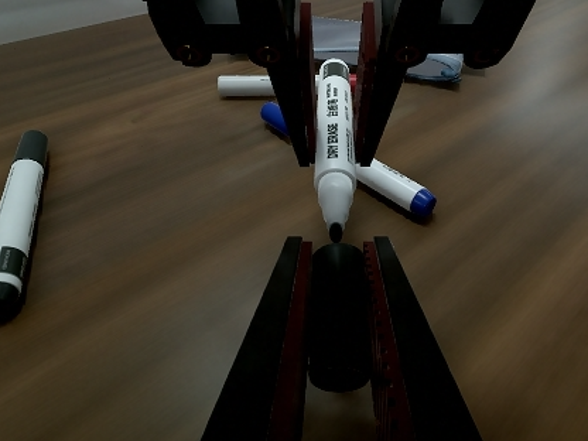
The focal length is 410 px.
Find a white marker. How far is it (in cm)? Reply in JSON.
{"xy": [338, 163], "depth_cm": 15.3}
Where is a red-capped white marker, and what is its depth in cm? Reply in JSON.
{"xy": [228, 89], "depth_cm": 33.9}
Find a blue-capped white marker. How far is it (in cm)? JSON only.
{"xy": [426, 202], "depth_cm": 22.5}
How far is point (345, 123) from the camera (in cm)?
17.7
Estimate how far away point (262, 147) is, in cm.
29.0
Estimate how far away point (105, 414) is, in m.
0.154
